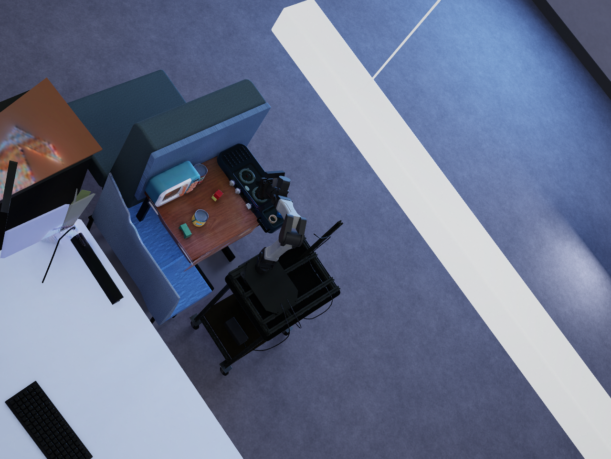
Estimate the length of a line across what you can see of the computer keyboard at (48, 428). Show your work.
Actual size ≈ 13.0 cm
Edge pixels: (33, 440), (63, 418)
Size in pixels = √((63 − 33)² + (440 − 418)²) = 37 px
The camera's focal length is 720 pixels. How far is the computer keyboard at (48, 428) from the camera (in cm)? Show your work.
Distance from the camera = focal length × actual size ÷ size in pixels = 720 × 13.0 ÷ 37 = 253.0 cm
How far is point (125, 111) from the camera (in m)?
3.736
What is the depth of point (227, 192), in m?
3.470
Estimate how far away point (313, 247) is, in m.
3.397
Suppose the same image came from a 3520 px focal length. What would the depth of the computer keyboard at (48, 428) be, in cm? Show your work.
Distance from the camera = focal length × actual size ÷ size in pixels = 3520 × 13.0 ÷ 37 = 1236.8 cm
